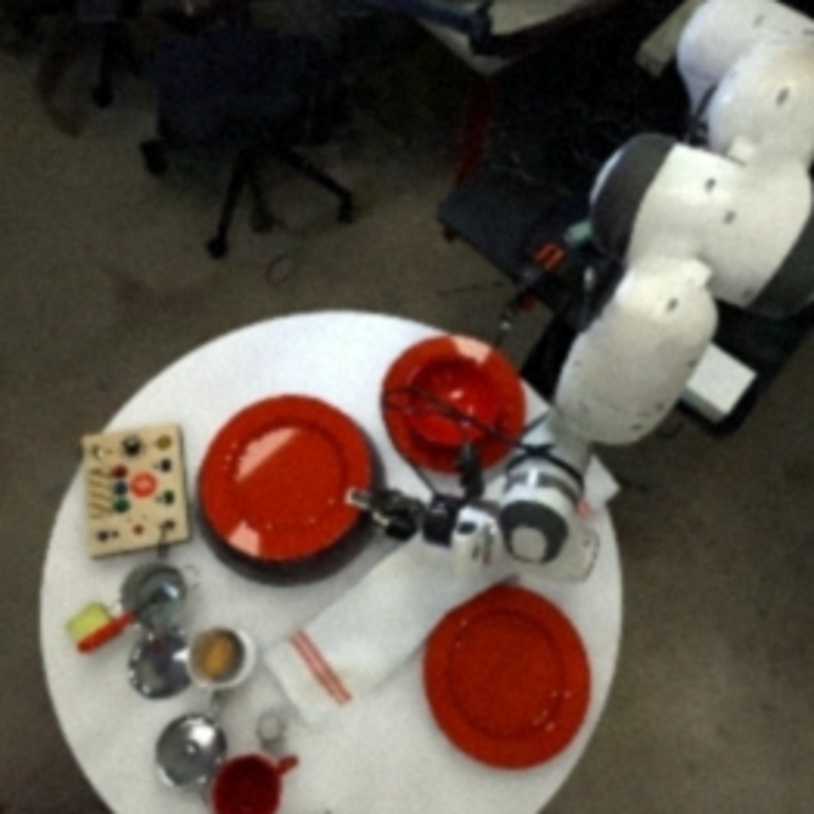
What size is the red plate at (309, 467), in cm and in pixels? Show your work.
True span ~ 25.2 cm
Opposite edges: (202, 476), (369, 476)
Span in the image = 369 - 202 = 167 px
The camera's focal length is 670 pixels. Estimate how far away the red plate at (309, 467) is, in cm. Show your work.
Depth = focal length * true span / span in the image = 670 * 25.2 / 167 = 101.1 cm
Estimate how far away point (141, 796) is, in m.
0.930
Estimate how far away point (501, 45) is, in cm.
98.2
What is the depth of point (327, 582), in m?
1.054
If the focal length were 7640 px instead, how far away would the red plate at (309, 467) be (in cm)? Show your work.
Depth = focal length * true span / span in the image = 7640 * 25.2 / 167 = 1152.9 cm
